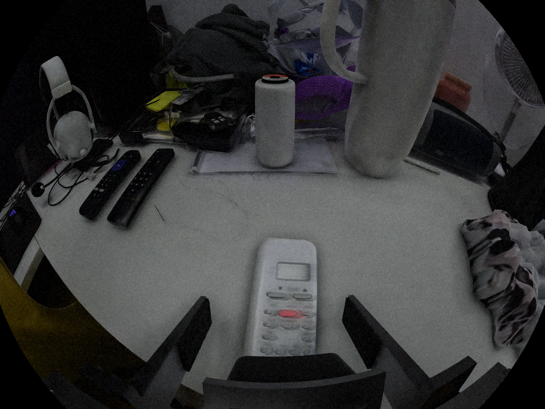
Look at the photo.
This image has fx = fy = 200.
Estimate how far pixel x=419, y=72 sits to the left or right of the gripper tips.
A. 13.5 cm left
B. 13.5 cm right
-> B
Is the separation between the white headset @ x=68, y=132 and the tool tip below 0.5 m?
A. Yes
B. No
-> A
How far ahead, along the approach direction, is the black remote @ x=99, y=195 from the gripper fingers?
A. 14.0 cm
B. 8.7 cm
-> B
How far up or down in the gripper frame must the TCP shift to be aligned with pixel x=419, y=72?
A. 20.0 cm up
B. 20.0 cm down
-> A
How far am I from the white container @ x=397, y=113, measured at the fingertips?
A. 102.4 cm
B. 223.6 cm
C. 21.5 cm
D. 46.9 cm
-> C
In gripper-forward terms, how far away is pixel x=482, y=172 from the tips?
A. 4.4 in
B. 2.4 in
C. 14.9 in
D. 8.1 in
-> A
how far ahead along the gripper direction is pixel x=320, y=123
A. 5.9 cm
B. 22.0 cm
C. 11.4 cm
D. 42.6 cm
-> B
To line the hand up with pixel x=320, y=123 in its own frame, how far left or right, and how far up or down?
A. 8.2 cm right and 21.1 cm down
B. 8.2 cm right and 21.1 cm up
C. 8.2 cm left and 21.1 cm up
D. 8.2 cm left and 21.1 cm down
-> B
